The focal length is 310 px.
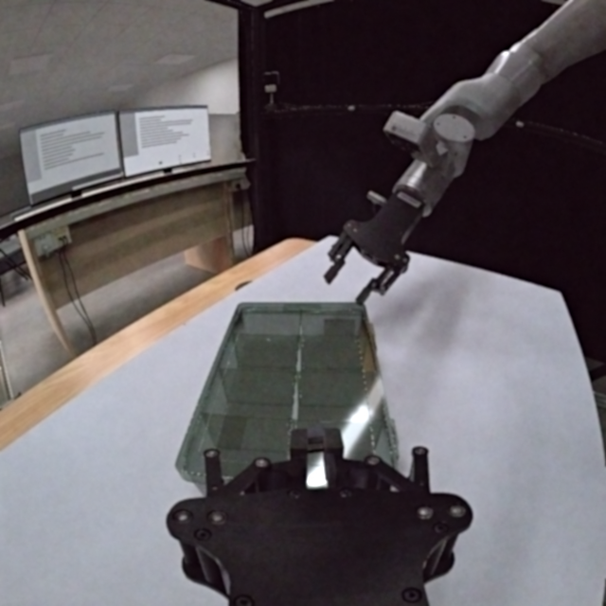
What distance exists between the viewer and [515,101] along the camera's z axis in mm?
325

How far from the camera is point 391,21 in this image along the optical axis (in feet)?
2.913

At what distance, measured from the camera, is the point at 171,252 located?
160.5cm

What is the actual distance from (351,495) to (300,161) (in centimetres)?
161.5

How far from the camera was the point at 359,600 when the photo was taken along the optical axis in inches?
1.68

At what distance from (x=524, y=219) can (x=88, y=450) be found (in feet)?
4.707

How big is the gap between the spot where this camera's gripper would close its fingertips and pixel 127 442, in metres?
0.181

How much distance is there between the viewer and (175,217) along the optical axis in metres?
1.555

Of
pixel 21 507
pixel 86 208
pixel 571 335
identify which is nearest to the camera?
pixel 21 507

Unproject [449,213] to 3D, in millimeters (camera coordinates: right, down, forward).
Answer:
(641, -392, 1203)

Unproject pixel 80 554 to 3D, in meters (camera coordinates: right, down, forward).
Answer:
(-0.154, 0.174, 0.121)

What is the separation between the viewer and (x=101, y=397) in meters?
0.255

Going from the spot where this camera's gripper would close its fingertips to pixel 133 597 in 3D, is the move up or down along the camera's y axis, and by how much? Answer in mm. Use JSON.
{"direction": "down", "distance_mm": 115}

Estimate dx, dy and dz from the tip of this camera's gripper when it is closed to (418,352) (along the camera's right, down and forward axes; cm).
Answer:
(12.1, -1.3, 18.1)

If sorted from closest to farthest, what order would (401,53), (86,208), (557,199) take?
(557,199) → (401,53) → (86,208)

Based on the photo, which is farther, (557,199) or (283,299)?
(557,199)

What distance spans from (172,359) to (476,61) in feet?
4.563

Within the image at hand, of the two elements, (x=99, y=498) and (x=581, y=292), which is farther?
(x=581, y=292)

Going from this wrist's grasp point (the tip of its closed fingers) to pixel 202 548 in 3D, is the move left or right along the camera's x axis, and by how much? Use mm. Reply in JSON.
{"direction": "left", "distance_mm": 32}

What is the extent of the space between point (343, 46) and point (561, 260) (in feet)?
4.540

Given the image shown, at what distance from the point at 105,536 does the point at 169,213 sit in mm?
1628

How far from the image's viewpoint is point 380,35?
3.091 ft

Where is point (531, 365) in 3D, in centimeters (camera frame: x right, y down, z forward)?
(26.6, 7.3, 28.4)

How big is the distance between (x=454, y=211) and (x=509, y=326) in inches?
39.18

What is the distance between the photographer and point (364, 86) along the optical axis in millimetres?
1131

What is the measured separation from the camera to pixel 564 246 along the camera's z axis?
95.0 centimetres

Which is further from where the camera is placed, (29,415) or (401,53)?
(401,53)
